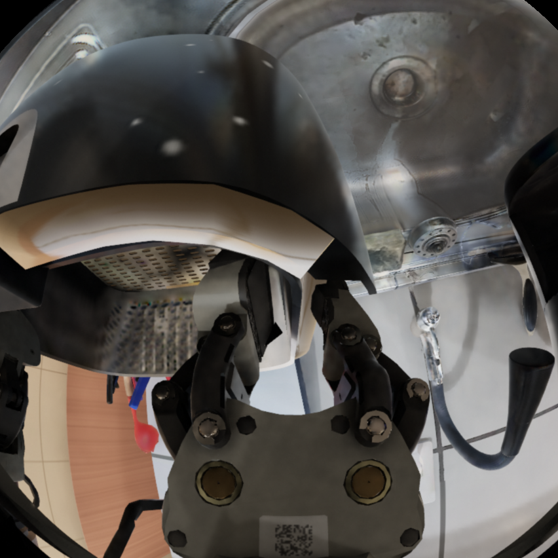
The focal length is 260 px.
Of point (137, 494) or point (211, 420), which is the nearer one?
point (211, 420)

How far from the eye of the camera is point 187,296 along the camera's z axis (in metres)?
0.283

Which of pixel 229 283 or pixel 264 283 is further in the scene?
pixel 264 283

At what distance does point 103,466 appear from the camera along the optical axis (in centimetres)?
87.5

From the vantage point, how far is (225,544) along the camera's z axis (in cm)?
3.9

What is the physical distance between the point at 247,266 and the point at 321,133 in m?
0.056

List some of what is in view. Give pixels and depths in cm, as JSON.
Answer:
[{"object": "red utensil", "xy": [141, 433], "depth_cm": 40.6}, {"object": "black air fryer basket", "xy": [181, 147], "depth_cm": 4.2}, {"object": "steel sink strainer", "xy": [436, 241], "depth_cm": 31.8}, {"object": "chrome tap", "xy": [429, 318], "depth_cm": 31.9}]

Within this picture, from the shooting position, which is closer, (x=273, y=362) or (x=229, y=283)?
(x=229, y=283)

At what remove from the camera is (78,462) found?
0.758 metres

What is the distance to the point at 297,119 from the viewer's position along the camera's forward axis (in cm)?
7.0

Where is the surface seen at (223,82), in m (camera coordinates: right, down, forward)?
(-0.016, -0.055, 0.057)

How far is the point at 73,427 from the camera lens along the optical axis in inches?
32.27

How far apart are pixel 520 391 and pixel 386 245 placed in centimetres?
23.9

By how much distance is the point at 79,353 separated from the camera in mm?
198

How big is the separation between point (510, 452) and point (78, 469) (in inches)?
59.75

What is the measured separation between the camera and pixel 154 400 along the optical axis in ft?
0.241

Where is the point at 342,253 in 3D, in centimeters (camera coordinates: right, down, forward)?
(1.6, -0.6, 6.3)

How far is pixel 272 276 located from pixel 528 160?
0.328 meters
